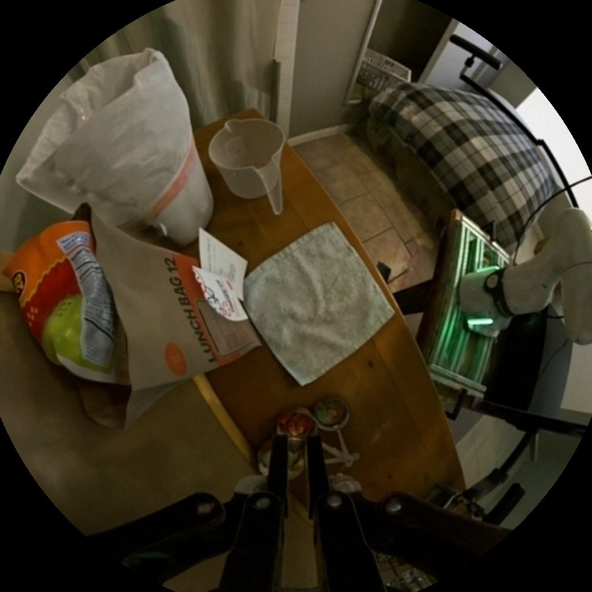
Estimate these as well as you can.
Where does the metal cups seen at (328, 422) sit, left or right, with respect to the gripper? right
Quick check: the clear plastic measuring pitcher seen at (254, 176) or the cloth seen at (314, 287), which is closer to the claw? cloth
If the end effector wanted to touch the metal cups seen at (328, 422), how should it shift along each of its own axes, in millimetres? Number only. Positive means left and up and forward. -58, -162, 262
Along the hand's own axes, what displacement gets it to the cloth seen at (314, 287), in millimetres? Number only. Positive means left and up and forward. -32, 85, 300
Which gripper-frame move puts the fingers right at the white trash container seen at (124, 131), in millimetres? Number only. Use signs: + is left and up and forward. 139, 209, 16
